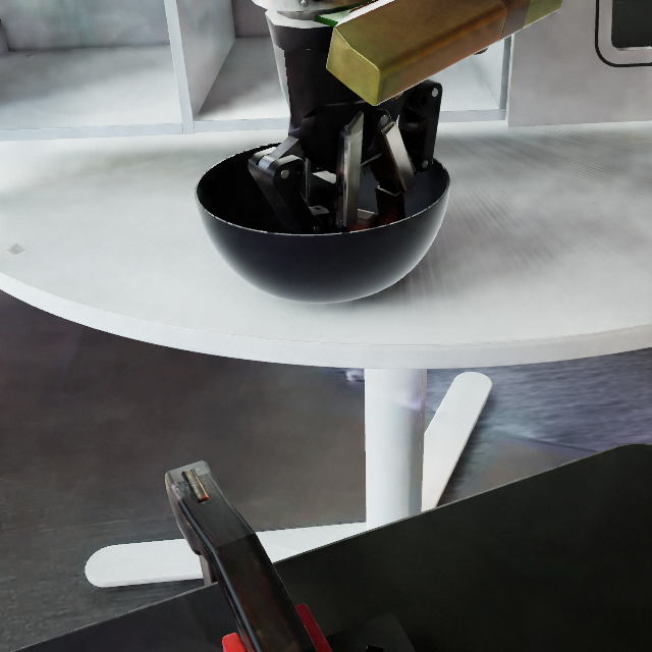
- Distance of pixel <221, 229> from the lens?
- It's roughly 48.0 centimetres from the lens.
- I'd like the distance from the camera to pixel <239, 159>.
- 57.6 centimetres.
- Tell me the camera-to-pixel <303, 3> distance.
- Depth: 39.3 centimetres.
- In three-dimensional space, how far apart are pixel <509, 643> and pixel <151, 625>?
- They're about 11.7 centimetres apart.
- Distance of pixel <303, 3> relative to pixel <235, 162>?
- They're about 19.3 centimetres apart.
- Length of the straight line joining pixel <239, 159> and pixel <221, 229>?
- Best guess: 11.5 centimetres.
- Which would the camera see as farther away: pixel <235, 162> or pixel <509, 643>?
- Pixel <235, 162>, I'd say.
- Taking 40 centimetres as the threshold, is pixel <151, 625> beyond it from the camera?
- No
